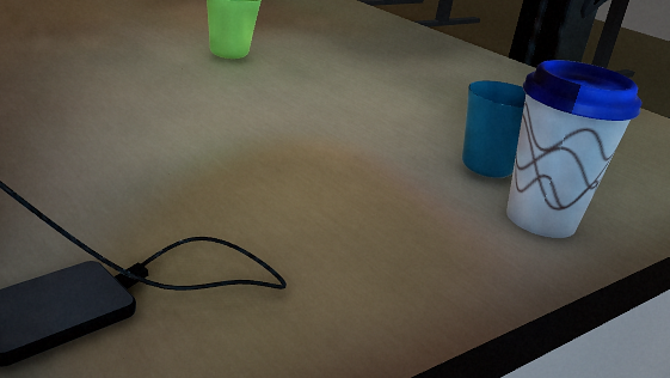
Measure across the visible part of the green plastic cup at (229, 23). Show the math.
True span ≈ 6.6 cm
Endpoints: (208, 23), (255, 23)
Span in pixels = 255 − 208 = 47 px
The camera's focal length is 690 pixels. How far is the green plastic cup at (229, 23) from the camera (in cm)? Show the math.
Distance = focal length × true span ÷ span in pixels = 690 × 6.6 ÷ 47 = 96.9 cm
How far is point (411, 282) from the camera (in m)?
0.53
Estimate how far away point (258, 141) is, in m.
0.73
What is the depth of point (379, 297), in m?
0.51
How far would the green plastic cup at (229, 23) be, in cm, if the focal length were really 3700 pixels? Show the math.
Distance = focal length × true span ÷ span in pixels = 3700 × 6.6 ÷ 47 = 519.6 cm
